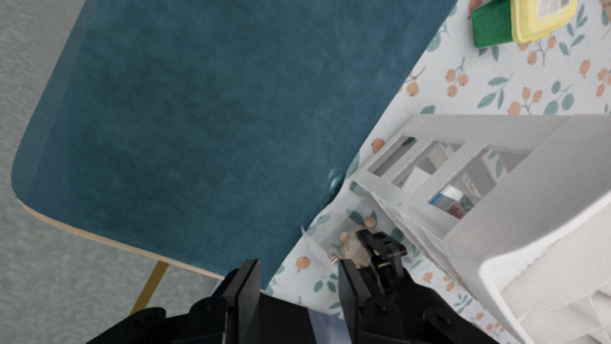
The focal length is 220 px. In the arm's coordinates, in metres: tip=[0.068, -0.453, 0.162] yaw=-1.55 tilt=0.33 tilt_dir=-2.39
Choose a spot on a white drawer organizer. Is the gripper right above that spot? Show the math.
White drawer organizer: at (542, 166)
Spot straight below the gripper: (270, 174)
Offset right in the picture ≈ 0.188 m
Offset up in the picture ≈ 0.048 m
Picture right, in the arm's axes = (cos(yaw), sin(yaw)) = (cos(-1.55), sin(-1.55)) = (0.021, -1.000)
Picture up, in the arm's axes = (-sin(yaw), cos(yaw)) = (1.000, 0.021)
Move = offset right × picture right + offset up × picture up = 0.188 × (0.021, -1.000) + 0.048 × (1.000, 0.021) = (0.052, -0.187) m
Target = tip + move = (0.068, -0.453) + (0.052, -0.187) = (0.120, -0.640) m
Distance to move = √(0.052² + (-0.187)²) = 0.194 m
Lined up (within 0.02 m)? 0.194 ≥ 0.02, so no
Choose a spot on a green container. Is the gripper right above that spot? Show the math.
Green container: at (496, 22)
Spot straight below the gripper: (270, 174)
Offset right in the picture ≈ 0.310 m
Offset up in the picture ≈ 0.205 m
Picture right, in the arm's axes = (cos(yaw), sin(yaw)) = (cos(-1.55), sin(-1.55)) = (0.021, -1.000)
Picture up, in the arm's axes = (-sin(yaw), cos(yaw)) = (1.000, 0.021)
Move = offset right × picture right + offset up × picture up = 0.310 × (0.021, -1.000) + 0.205 × (1.000, 0.021) = (0.212, -0.306) m
Target = tip + move = (0.068, -0.453) + (0.212, -0.306) = (0.280, -0.759) m
Distance to move = √(0.212² + (-0.306)²) = 0.372 m
Lined up (within 0.02 m)? 0.372 ≥ 0.02, so no
